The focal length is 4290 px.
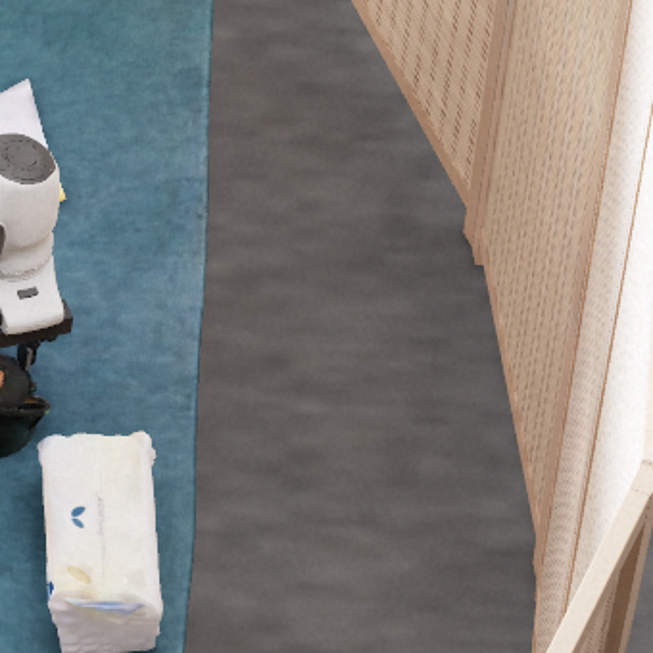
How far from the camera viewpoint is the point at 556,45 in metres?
4.896

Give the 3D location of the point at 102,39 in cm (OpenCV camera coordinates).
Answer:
(-25.3, -32.4, 484.9)

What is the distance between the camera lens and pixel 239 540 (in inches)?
209.34

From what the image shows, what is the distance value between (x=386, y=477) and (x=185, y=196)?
2.555 feet

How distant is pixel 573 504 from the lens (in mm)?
4491

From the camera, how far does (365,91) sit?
5.760 m

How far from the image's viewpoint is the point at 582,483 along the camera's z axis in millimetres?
4235

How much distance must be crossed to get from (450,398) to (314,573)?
0.322 metres

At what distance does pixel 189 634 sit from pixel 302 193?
0.706 metres

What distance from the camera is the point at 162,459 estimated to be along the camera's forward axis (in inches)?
177.47

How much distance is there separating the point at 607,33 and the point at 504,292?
0.865 metres

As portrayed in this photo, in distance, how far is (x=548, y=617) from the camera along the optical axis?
4.839m

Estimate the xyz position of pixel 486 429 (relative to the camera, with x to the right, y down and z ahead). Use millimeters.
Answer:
(203, 130, 5437)

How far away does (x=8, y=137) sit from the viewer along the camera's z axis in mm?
4235

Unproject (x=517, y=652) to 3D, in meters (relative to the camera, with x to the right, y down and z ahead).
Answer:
(0.233, 0.397, 5.240)

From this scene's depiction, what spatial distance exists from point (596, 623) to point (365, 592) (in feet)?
6.320

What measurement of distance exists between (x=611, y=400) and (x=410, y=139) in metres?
1.841

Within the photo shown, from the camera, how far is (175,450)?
4.516 meters
